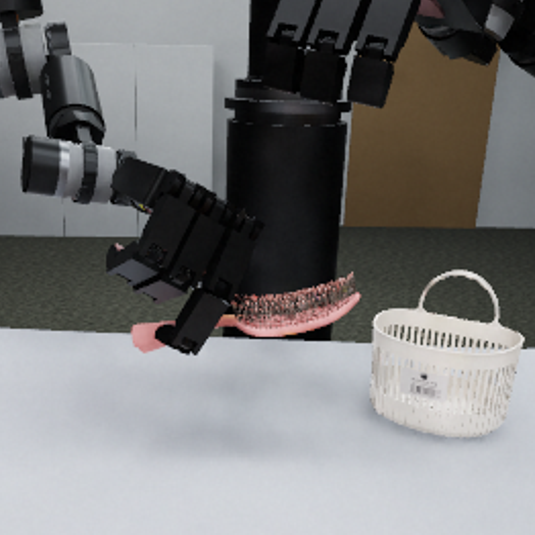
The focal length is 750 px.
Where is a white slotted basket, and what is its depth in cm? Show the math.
Position in the image: (403, 386)
Endpoints: (371, 348), (518, 358)
Size in pixels = sqrt((518 - 371)^2 + (358 - 348)^2) = 147 px
True size: about 15.2 cm
Distance = focal length * true size / size in pixels = 750 * 15.2 / 147 = 77.6 cm
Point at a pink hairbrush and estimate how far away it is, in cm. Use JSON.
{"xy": [258, 327], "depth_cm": 68.0}
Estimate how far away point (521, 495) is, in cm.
70.1
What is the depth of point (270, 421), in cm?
83.1
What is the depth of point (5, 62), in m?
1.05
